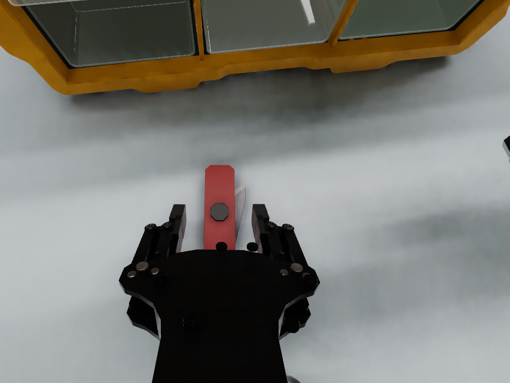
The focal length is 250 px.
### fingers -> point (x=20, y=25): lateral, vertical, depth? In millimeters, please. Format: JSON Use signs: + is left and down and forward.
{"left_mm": 133, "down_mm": -118, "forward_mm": 50}

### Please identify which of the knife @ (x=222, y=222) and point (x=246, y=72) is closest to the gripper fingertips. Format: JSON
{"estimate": "knife @ (x=222, y=222)"}

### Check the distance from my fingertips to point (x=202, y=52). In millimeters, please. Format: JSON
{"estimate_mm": 142}

